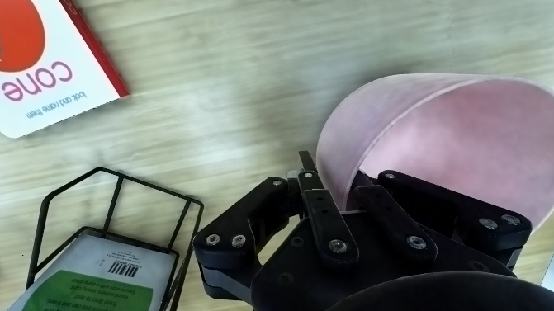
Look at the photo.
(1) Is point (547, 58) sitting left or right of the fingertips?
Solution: right
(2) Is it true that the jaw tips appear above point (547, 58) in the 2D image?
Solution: no
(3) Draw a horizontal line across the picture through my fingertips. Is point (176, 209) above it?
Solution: no
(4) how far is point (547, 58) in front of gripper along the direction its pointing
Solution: 4 cm
